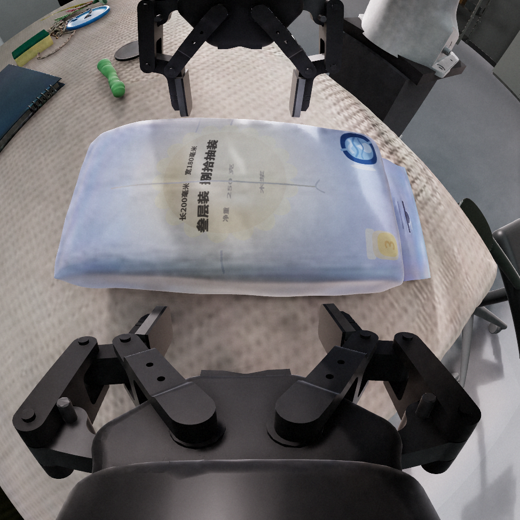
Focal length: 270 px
For the hand to aim right at the black round disc at column 121, row 55, up or down according to its camera?
1) up
2) down

1

How far ahead, along the approach direction, is the dark blue spiral notebook at column 24, row 96 from the gripper fingers?
1) 15.0 cm
2) 7.6 cm
3) 29.7 cm

1

Looking down the gripper's axis, how far ahead of the tips is the tissue pack at column 230, row 175?

0.7 cm

Using the camera on the wrist, should the hand be nudged up or down to point right at point column 274, row 342?
1) up
2) down

2

